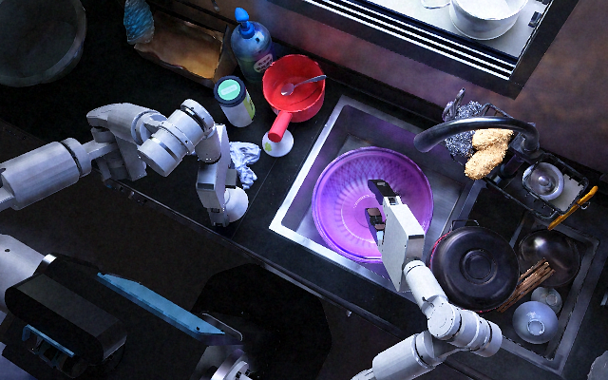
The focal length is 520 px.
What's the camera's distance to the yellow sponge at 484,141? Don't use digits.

one hundred twelve centimetres

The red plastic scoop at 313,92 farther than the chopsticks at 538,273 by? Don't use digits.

twenty-two centimetres

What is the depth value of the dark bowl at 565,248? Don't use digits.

one hundred thirty-one centimetres

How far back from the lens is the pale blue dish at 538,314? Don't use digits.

one hundred twenty-eight centimetres

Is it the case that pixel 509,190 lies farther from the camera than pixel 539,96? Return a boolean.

true

